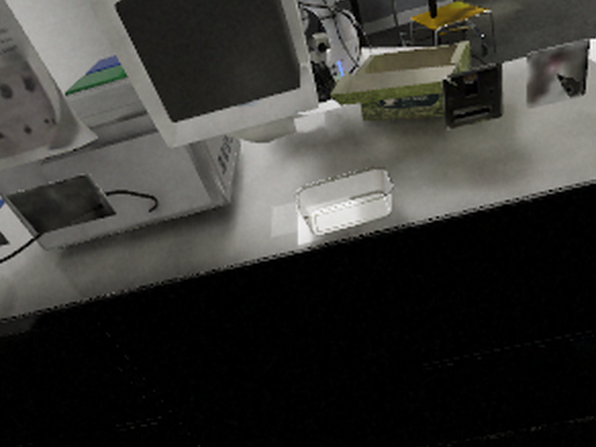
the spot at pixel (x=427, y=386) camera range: 43.3 inches.
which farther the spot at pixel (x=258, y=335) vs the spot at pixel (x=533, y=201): The spot at pixel (x=258, y=335).
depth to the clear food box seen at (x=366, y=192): 36.0 inches.
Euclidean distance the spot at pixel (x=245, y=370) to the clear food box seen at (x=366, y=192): 18.9 inches.
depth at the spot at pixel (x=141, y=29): 24.5 inches.
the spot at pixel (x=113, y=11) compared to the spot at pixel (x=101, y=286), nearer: The spot at pixel (x=113, y=11).
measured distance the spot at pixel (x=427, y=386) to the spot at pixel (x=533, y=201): 21.3 inches.
